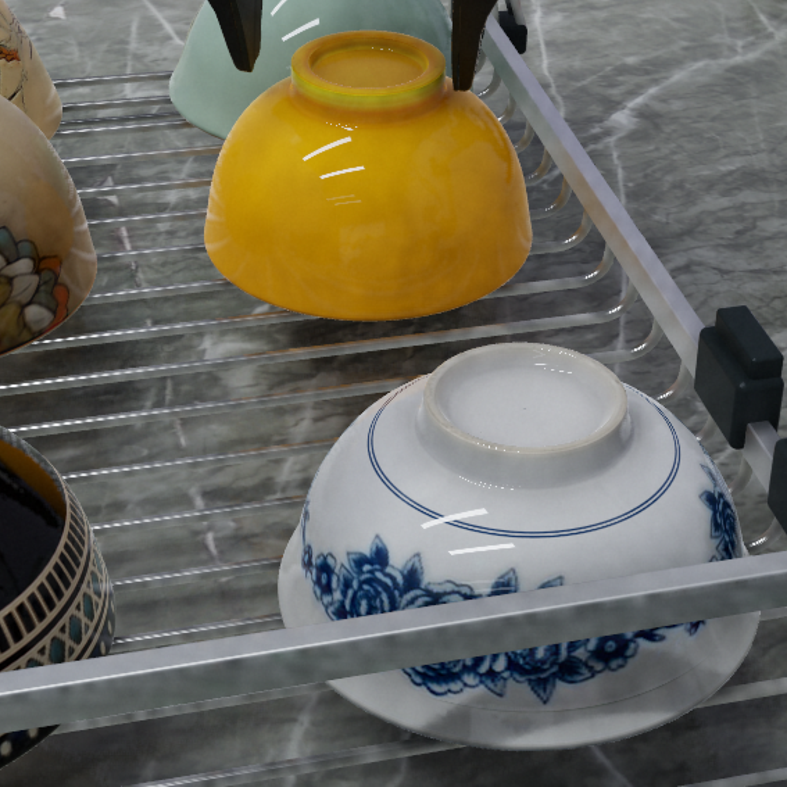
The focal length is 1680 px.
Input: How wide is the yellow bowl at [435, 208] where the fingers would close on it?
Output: 10.1 cm.
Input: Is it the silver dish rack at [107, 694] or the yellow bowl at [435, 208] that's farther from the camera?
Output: The yellow bowl.
